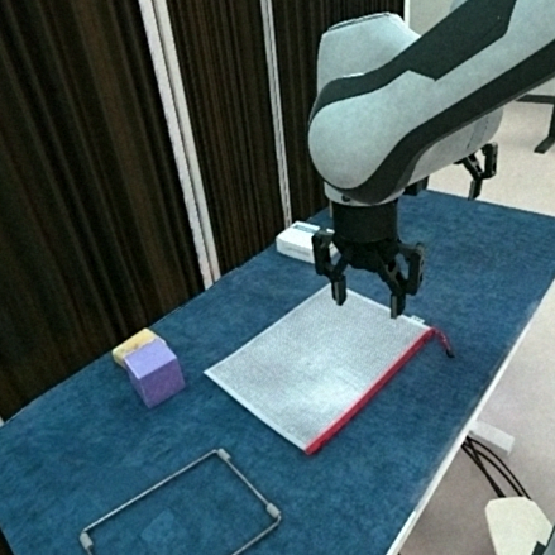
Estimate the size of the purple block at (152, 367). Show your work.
Actual span ≈ 9.9 cm
Opposite edges: (140, 347), (169, 396)
Span in pixels = √((169 - 140)² + (396 - 347)²) = 57 px
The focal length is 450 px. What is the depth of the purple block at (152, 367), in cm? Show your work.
Depth = focal length · actual span / span in pixels = 450 · 9.9 / 57 = 78.2 cm
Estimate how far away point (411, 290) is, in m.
0.53
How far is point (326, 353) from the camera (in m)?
0.83
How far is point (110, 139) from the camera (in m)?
0.87
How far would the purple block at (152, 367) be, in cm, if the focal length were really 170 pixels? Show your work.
Depth = focal length · actual span / span in pixels = 170 · 9.9 / 57 = 29.5 cm
